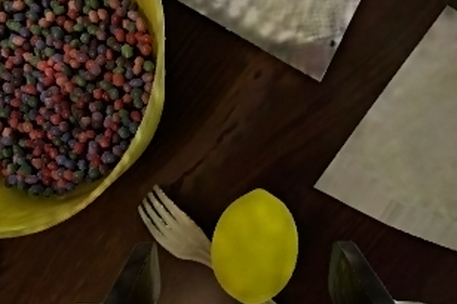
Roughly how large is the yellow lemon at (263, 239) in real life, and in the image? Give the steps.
Actual size ~ 5.1 cm
Endpoints: (219, 283), (290, 213)
Apparent size = sqrt((290 - 219)**2 + (283 - 213)**2) = 100 px
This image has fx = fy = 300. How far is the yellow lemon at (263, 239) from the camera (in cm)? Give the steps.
Depth = focal length * actual size / apparent size = 300 * 5.1 / 100 = 15.3 cm
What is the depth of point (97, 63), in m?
0.17
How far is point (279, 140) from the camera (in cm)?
18.4
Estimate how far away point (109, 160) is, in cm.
16.8
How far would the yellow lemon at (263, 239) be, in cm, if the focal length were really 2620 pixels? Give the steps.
Depth = focal length * actual size / apparent size = 2620 * 5.1 / 100 = 133.6 cm
